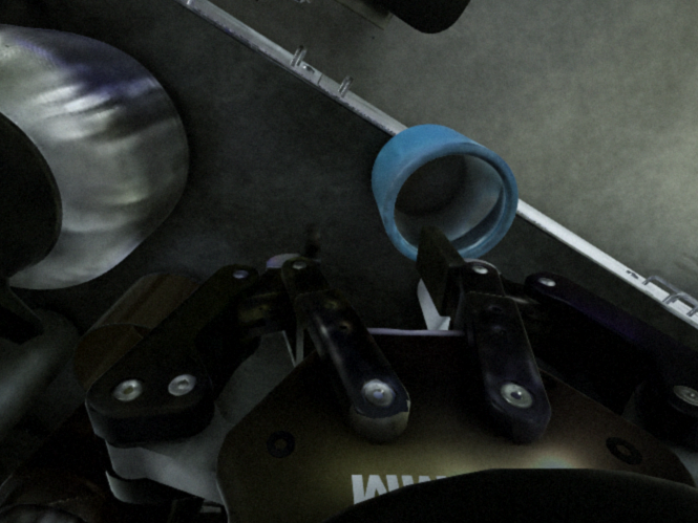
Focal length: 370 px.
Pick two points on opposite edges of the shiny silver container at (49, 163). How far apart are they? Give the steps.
Real size ≈ 15.5 cm
Endpoints: (49, 29), (49, 289)
Size in the image = 289 - 29 = 260 px
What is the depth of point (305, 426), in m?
0.069
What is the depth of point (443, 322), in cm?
28.2
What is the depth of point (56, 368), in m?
0.356
